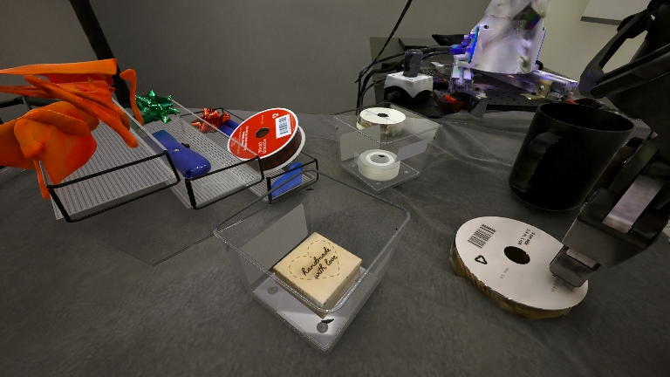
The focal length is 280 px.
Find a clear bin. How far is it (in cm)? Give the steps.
Pixel: (264, 223)
Edges: (251, 201), (374, 288)
Span in the image = √((374 − 251)² + (288 − 201)²) = 151 px
Actual span ≈ 10.8 cm
Distance = focal length × actual span ÷ span in the image = 280 × 10.8 ÷ 151 = 20.0 cm
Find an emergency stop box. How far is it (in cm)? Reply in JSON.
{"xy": [397, 88], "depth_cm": 60.0}
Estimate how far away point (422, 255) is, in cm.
26.1
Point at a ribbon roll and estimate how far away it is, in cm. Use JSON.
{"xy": [514, 278], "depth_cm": 22.0}
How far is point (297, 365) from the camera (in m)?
0.186
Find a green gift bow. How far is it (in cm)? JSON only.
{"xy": [162, 103], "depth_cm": 40.1}
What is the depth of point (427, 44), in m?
1.202
